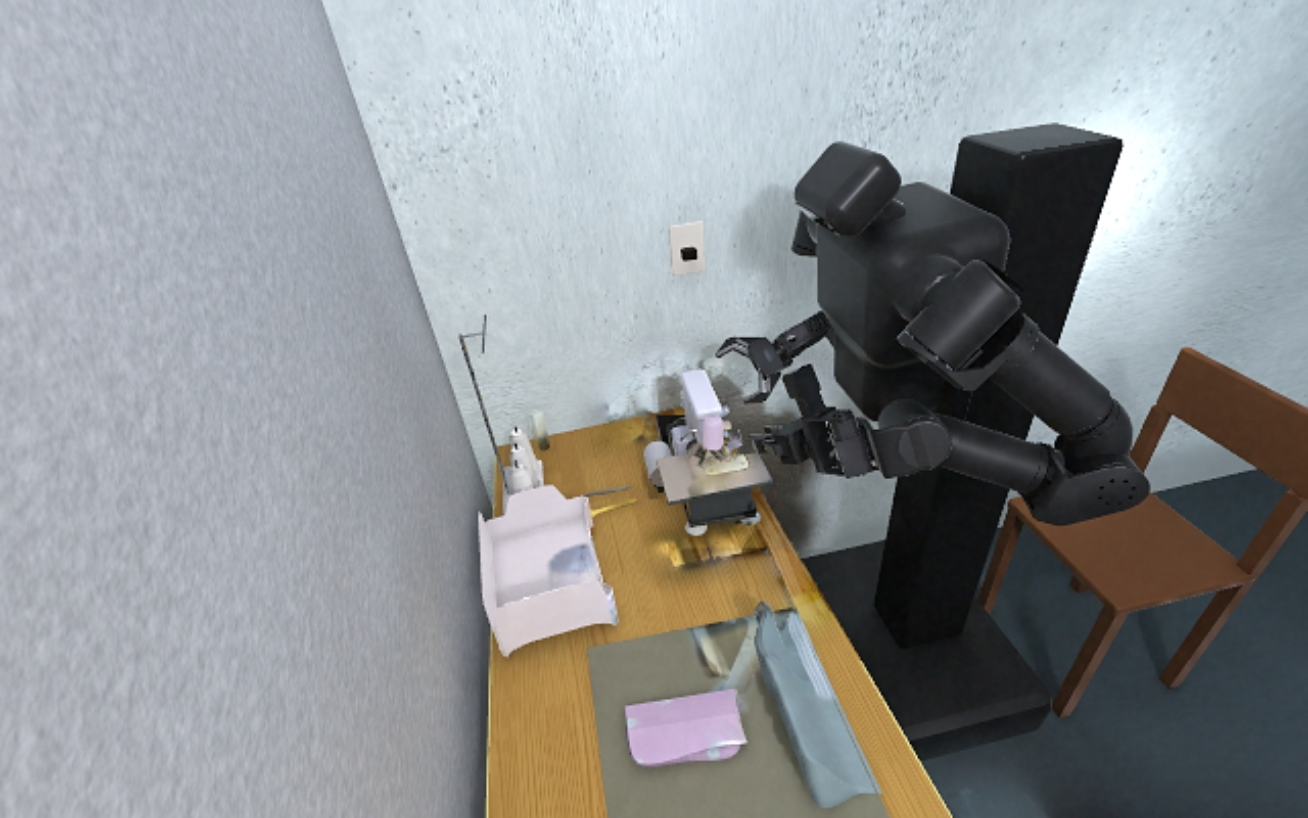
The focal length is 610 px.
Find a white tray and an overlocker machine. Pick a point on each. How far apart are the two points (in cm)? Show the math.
White tray: pixel (518, 571), depth ≈ 109.6 cm
Overlocker machine: pixel (712, 471), depth ≈ 115.1 cm
Offset across the image ≈ 39.4 cm
Depth offset = 115.1 - 109.6 = 5.5 cm
Total distance = √(offset across the image² + depth offset²) = √(39.4² + 5.5²) = 39.8 cm
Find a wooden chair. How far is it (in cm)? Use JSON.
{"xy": [1170, 565], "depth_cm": 140.7}
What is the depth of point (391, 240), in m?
1.08
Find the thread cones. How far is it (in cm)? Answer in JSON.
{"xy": [522, 481], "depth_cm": 118.9}
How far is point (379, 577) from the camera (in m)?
0.73
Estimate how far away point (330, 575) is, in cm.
60.9
